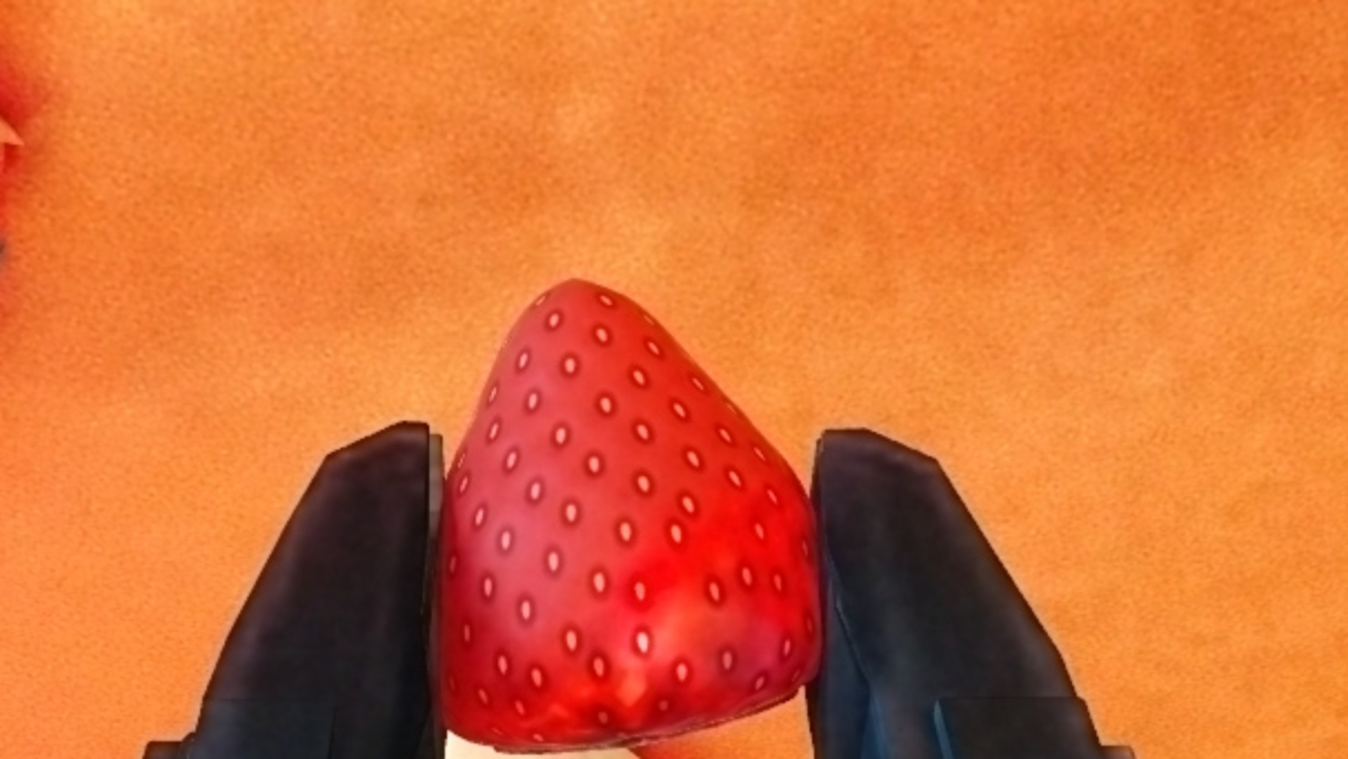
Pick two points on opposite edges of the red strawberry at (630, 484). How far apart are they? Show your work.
Physical span ≈ 4.1 cm
Edge pixels: (630, 298), (630, 747)
Apparent span = 747 - 298 = 449 px
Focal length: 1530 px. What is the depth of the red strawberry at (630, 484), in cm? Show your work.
Depth = focal length · physical span / apparent span = 1530 · 4.1 / 449 = 14.0 cm
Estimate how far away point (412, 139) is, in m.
0.193
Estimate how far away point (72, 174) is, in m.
0.195
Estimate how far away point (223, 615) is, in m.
0.239
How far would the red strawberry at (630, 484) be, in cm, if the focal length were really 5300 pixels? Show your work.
Depth = focal length · physical span / apparent span = 5300 · 4.1 / 449 = 48.4 cm
